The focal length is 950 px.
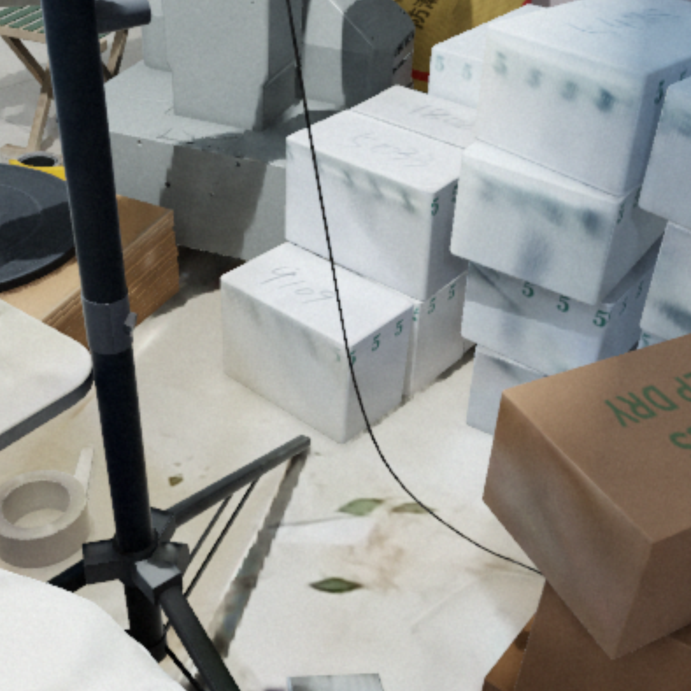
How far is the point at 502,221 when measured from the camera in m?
1.159

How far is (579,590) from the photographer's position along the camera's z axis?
0.703 metres

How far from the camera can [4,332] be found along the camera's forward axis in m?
0.754

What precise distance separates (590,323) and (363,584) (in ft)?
1.407

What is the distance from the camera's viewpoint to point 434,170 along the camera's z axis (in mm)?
1287

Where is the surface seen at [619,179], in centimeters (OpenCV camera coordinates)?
(30.9, -18.7, 105.3)

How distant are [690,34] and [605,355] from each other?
0.406 m

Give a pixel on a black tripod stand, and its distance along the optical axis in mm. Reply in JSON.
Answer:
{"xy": [125, 558], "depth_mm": 827}

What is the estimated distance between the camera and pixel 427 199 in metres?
1.246

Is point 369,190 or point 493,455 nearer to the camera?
point 493,455

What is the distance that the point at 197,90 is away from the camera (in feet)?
5.247

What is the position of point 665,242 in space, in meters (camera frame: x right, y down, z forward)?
(0.362, -0.116, 1.055)

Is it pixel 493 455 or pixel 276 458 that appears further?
pixel 276 458

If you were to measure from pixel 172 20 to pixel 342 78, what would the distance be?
30.8 cm

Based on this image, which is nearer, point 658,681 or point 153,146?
point 658,681

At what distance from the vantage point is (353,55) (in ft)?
5.415

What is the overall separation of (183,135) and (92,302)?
3.110 ft

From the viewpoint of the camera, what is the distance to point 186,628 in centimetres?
81.1
